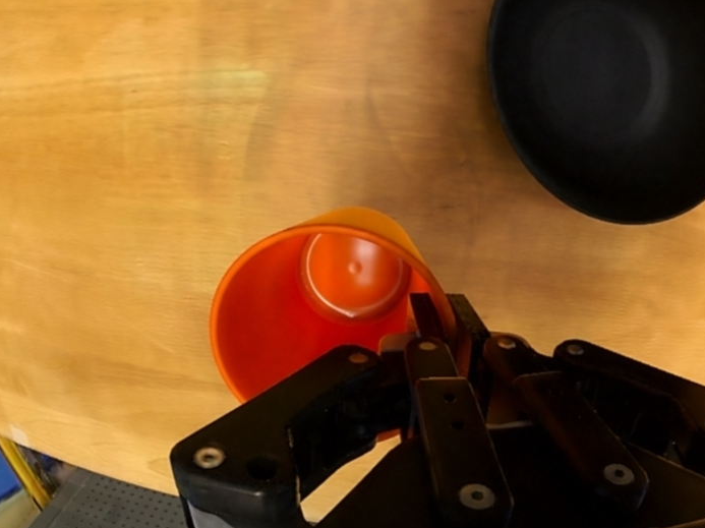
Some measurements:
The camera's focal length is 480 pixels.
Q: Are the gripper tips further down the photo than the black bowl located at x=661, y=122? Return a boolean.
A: True.
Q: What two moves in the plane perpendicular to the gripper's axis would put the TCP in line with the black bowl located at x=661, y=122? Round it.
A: 0.18m to the right; 0.07m up.
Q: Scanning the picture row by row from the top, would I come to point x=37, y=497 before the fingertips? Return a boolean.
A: False.
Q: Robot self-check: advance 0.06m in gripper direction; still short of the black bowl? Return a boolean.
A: True
